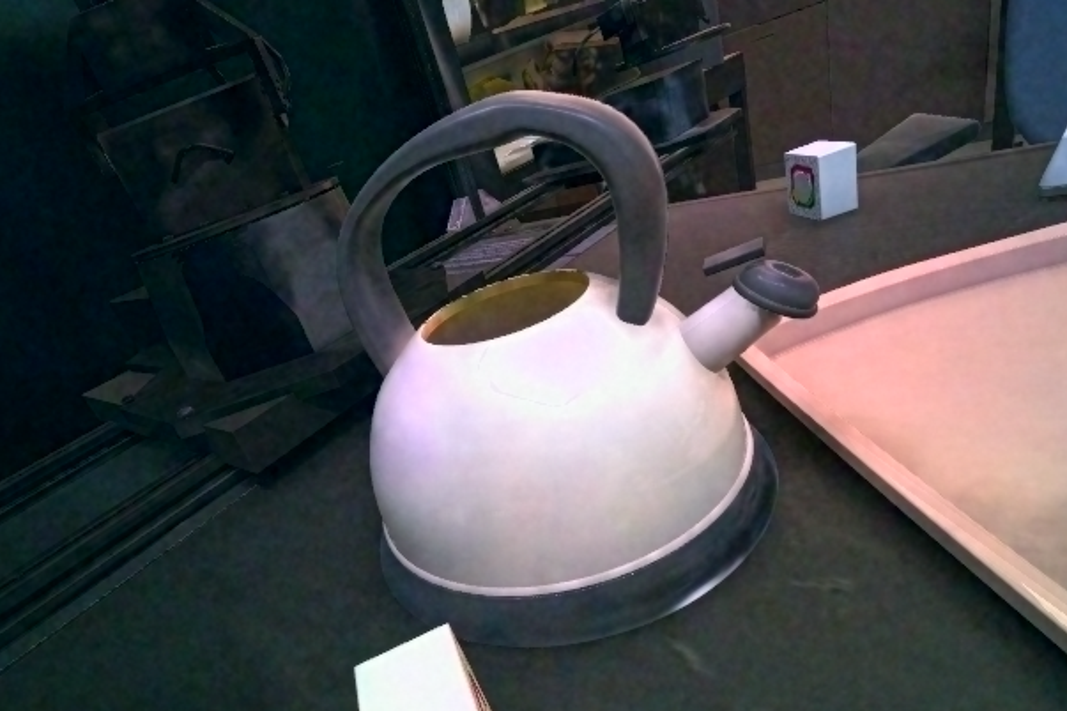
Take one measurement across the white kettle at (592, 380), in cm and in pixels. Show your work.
Physical span: about 13.1 cm
Opposite edges: (548, 90), (631, 629)
Apparent span = sqrt((631 - 548)^2 + (629 - 90)^2) = 545 px
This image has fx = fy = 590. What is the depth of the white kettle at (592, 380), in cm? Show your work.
Distance = focal length * physical span / apparent span = 590 * 13.1 / 545 = 14.2 cm
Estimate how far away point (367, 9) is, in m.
0.57
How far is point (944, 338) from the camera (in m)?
0.21
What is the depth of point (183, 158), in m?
0.31
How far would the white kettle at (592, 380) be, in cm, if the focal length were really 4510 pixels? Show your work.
Distance = focal length * physical span / apparent span = 4510 * 13.1 / 545 = 108.4 cm
